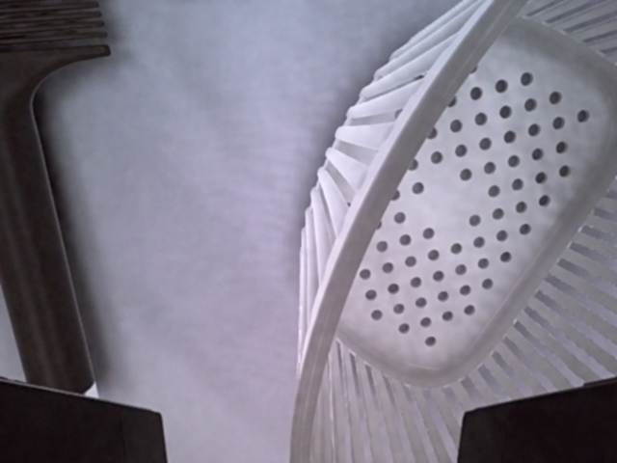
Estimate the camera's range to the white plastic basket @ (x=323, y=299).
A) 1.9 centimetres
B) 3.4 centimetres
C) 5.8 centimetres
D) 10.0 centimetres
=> C
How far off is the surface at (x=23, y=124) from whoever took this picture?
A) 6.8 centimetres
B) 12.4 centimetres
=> B
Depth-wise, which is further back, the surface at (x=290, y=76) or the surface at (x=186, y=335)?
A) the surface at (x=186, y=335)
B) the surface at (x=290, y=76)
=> A
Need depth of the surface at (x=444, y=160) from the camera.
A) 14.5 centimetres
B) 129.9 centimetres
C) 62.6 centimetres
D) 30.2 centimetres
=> A
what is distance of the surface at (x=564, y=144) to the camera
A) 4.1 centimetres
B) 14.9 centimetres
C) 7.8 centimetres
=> B
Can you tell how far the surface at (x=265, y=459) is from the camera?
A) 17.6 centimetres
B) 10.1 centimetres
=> A
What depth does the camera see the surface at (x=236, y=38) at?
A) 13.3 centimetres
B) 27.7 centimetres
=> A
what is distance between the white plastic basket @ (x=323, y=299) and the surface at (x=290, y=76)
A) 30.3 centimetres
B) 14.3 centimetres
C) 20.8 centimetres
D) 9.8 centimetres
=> D
